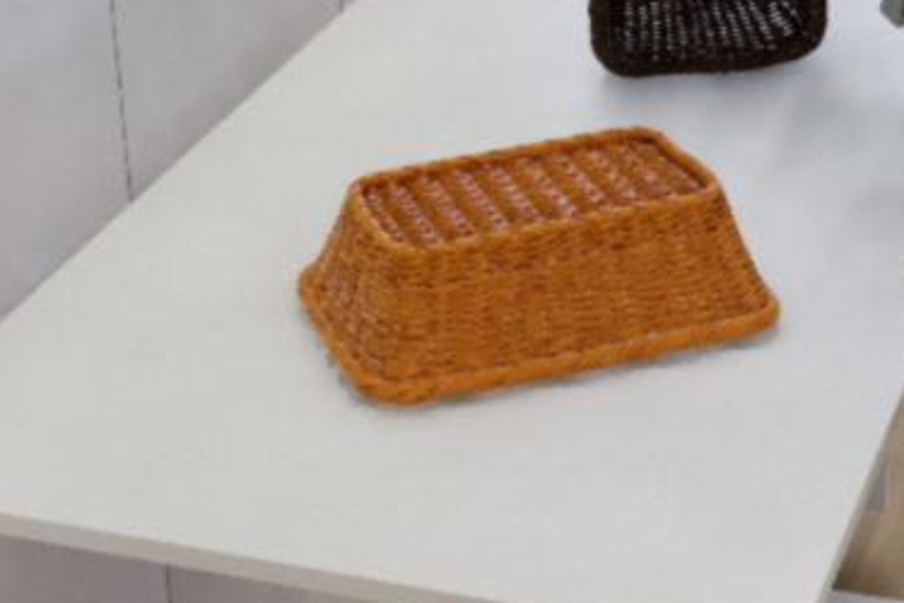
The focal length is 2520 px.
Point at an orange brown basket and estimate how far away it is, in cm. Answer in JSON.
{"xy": [507, 201], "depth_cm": 166.5}
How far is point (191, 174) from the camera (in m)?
1.921
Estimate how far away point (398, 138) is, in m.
1.971
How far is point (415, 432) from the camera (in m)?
1.561
